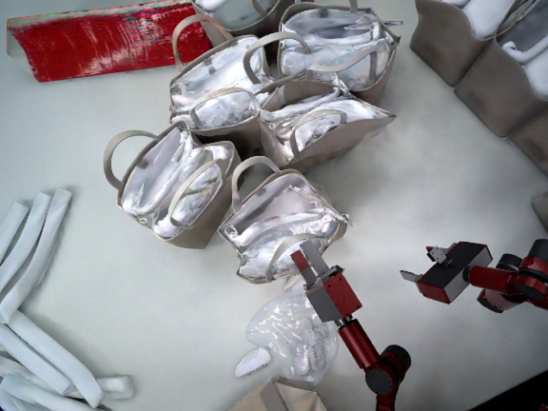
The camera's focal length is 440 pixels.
How much distance separates the camera from the white roll at <67, 360>? Answer: 130 centimetres
How much distance separates the camera from the spot at pixel <125, 283>? Answer: 137 centimetres
How much distance separates the camera from the upright stuffed beige tote at <284, 196>? Answer: 115 centimetres
How much distance separates the camera from the spot at pixel <420, 316>? Answer: 127 centimetres
How much distance separates the camera from the spot at pixel <378, 337>? Answer: 127 centimetres
